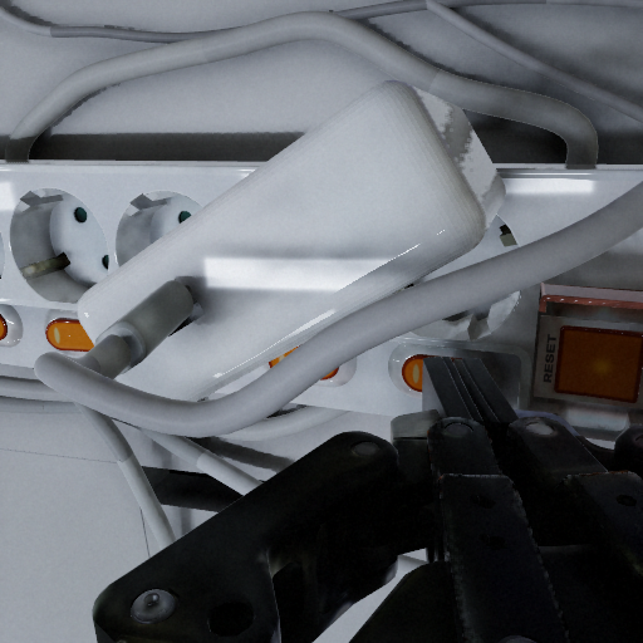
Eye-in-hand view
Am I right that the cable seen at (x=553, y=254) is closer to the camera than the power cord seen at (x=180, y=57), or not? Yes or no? Yes.
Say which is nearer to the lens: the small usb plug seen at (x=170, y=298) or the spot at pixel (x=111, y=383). The spot at pixel (x=111, y=383).
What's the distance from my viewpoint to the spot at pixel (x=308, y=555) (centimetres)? 10.0cm.
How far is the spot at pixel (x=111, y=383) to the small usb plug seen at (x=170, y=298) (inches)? 1.4in.
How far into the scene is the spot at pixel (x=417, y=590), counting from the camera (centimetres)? 8.4cm.
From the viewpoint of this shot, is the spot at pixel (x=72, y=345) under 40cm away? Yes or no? Yes.
